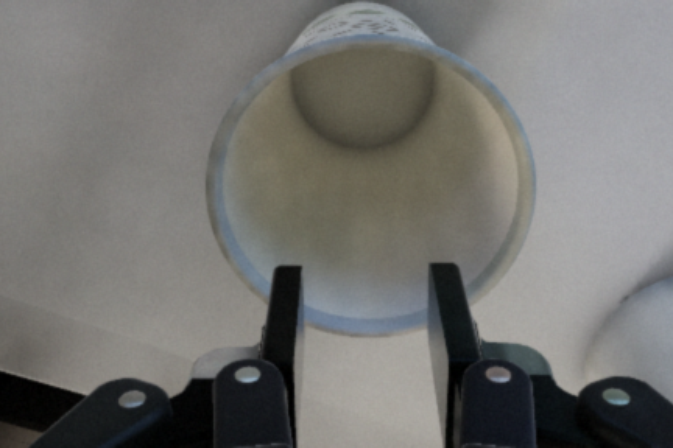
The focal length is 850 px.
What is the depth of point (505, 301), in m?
0.377
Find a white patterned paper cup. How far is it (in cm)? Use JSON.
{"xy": [338, 117], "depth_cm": 32.9}
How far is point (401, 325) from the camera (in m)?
0.247
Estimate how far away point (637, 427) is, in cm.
13.0
